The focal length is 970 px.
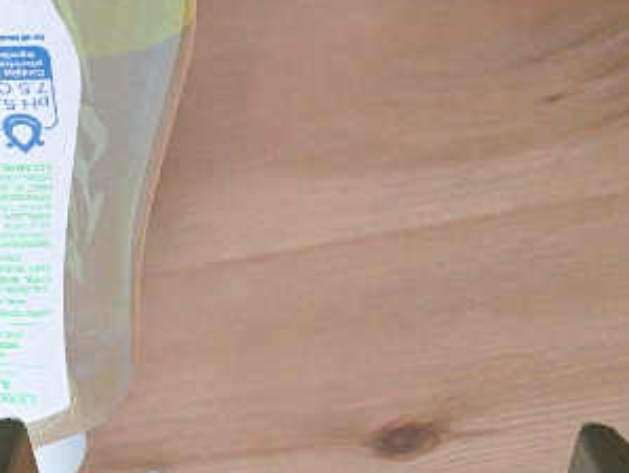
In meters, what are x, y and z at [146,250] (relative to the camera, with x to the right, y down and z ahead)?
(-0.036, 0.003, 0.207)

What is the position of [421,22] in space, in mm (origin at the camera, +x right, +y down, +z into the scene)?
(19, -38, 173)

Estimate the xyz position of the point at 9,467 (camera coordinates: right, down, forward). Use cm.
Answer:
(-3.4, 2.6, 10.8)

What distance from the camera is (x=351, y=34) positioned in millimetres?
174

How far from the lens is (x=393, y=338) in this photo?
23.0 centimetres

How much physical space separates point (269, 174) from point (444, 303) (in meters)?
0.055

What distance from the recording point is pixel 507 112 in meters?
0.188

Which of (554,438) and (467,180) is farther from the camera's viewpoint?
(554,438)

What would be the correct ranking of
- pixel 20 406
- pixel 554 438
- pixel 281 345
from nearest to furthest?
pixel 20 406
pixel 281 345
pixel 554 438

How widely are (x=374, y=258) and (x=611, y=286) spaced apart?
5.5 cm

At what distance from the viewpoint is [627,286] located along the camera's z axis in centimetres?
22.2

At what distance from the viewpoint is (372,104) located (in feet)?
0.606

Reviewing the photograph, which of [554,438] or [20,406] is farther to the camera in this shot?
[554,438]

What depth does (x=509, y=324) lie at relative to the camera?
22.9cm

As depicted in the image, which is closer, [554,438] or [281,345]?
[281,345]

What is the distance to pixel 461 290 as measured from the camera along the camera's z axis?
22.1cm

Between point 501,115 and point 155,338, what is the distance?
9.5cm

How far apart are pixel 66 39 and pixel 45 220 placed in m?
0.034

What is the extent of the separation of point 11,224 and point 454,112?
0.086 metres

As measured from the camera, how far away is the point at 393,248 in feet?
0.691

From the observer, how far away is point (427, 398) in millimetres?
246

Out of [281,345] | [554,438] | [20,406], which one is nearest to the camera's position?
[20,406]

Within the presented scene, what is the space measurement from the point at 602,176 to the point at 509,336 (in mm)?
50
